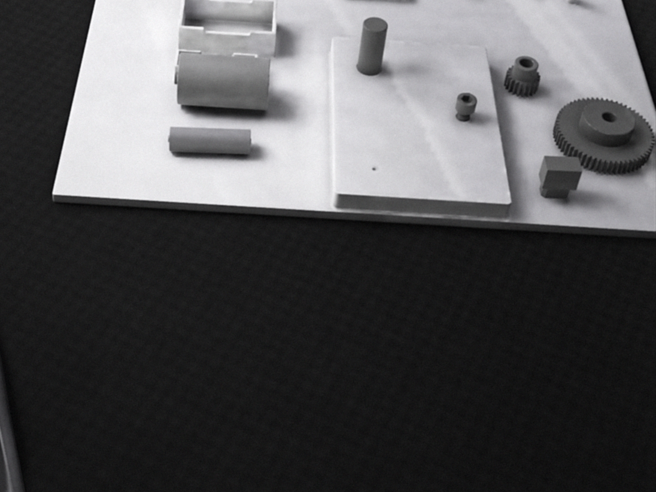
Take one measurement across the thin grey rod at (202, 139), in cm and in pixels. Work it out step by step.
Physical size: about 5.1 cm
Opposite edges: (168, 138), (251, 141)
Size in pixels = sqrt((251 - 168)^2 + (141 - 138)^2) = 83 px
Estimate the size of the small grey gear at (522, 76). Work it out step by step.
Physical size: about 2.8 cm
Opposite edges: (518, 96), (528, 56)
Size in pixels = sqrt((528 - 518)^2 + (96 - 56)^2) = 41 px
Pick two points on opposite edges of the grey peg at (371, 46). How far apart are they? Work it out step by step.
Physical size: about 4.0 cm
Opposite edges: (368, 75), (376, 17)
Size in pixels = sqrt((376 - 368)^2 + (75 - 17)^2) = 59 px
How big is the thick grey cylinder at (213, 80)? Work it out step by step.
Physical size: about 6.2 cm
Opposite edges: (174, 78), (269, 84)
Size in pixels = sqrt((269 - 174)^2 + (84 - 78)^2) = 95 px
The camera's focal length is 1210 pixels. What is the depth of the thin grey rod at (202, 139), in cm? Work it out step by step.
Distance from the camera = focal length * physical size / size in pixels = 1210 * 5.1 / 83 = 74.3 cm
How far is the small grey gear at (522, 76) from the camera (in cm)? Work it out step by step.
Distance from the camera = focal length * physical size / size in pixels = 1210 * 2.8 / 41 = 82.6 cm
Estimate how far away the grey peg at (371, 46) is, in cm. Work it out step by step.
Distance from the camera = focal length * physical size / size in pixels = 1210 * 4.0 / 59 = 82.0 cm
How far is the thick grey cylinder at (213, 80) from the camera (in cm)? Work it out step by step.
Distance from the camera = focal length * physical size / size in pixels = 1210 * 6.2 / 95 = 79.0 cm
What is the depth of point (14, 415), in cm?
61.0
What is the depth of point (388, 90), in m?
0.78
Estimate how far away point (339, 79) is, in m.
0.79
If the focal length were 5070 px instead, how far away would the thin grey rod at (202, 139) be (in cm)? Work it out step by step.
Distance from the camera = focal length * physical size / size in pixels = 5070 * 5.1 / 83 = 311.5 cm
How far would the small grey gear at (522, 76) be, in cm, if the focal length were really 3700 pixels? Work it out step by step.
Distance from the camera = focal length * physical size / size in pixels = 3700 * 2.8 / 41 = 252.7 cm
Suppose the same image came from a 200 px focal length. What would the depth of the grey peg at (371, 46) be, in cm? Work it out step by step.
Distance from the camera = focal length * physical size / size in pixels = 200 * 4.0 / 59 = 13.6 cm
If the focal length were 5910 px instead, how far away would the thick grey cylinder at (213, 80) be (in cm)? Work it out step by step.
Distance from the camera = focal length * physical size / size in pixels = 5910 * 6.2 / 95 = 385.7 cm
